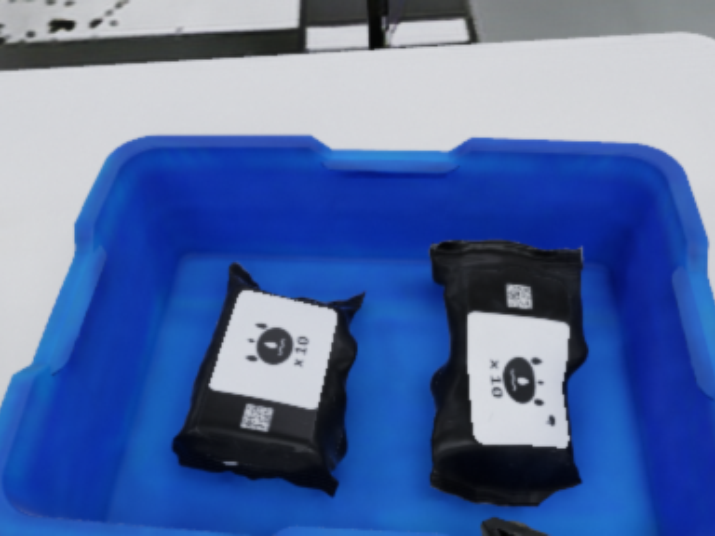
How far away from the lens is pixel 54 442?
346mm

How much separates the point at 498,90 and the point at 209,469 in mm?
366

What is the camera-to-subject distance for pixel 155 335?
43.9 centimetres

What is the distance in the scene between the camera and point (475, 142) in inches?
16.75

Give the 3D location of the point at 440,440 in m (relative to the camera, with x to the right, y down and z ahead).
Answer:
(0.039, 0.080, 0.356)

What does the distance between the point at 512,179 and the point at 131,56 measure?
67.32 inches

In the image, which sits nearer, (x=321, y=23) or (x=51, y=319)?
(x=51, y=319)

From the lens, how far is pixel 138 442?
401 mm

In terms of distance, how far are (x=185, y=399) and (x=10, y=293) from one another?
0.472ft

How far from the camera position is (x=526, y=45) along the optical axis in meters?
0.618

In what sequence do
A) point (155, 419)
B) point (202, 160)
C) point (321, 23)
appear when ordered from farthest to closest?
point (321, 23), point (202, 160), point (155, 419)

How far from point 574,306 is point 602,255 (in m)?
0.077

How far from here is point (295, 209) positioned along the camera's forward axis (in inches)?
17.91

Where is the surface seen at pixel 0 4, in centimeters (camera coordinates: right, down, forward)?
(-98.1, -72.5, 211.4)

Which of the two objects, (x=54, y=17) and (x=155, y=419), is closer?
(x=155, y=419)

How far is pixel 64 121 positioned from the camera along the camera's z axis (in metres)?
0.578

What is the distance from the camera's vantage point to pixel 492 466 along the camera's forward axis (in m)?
0.360
